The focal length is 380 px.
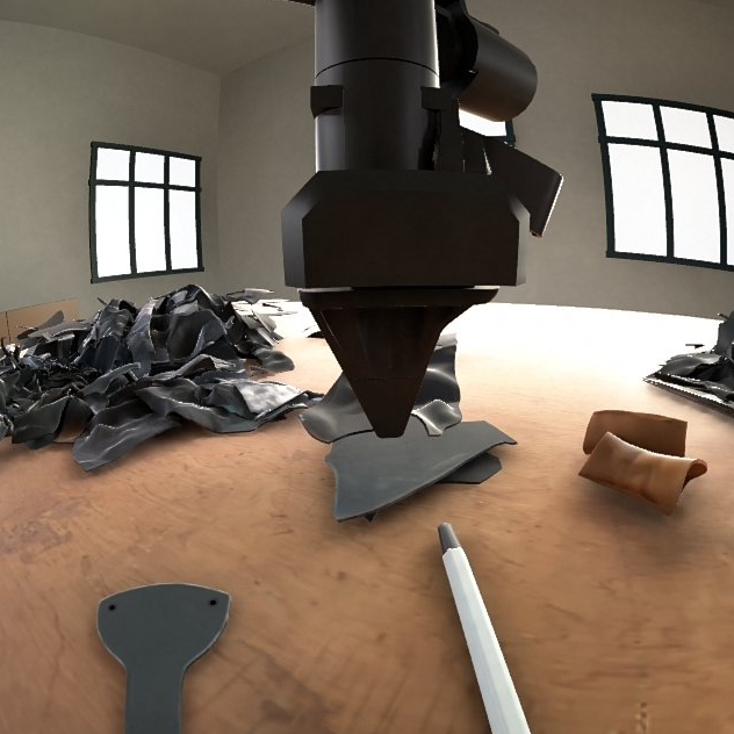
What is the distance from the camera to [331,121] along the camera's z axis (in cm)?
12.9

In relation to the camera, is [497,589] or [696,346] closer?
[497,589]

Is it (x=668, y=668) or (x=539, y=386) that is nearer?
(x=668, y=668)

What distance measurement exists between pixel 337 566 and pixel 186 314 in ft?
1.18

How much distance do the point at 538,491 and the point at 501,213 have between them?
128mm

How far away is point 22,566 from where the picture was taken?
0.09 meters

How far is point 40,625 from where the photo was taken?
0.07m

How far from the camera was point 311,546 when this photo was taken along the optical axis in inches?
5.08

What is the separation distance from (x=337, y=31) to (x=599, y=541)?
0.748 ft

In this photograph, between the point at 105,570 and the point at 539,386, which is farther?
the point at 539,386

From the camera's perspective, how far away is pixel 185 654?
2.95 inches

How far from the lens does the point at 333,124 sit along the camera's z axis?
129 millimetres

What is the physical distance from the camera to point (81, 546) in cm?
11.3

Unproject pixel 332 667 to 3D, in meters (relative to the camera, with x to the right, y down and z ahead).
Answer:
(-0.009, 0.080, 0.078)

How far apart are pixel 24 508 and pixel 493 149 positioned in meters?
0.28

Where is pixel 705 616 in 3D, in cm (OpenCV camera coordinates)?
(10.7, 7.9, 6.5)

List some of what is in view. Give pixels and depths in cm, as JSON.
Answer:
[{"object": "curled brown leather", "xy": [628, 462], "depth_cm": 13.0}, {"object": "white marker pen", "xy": [467, 603], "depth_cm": 9.0}]

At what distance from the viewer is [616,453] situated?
0.454ft
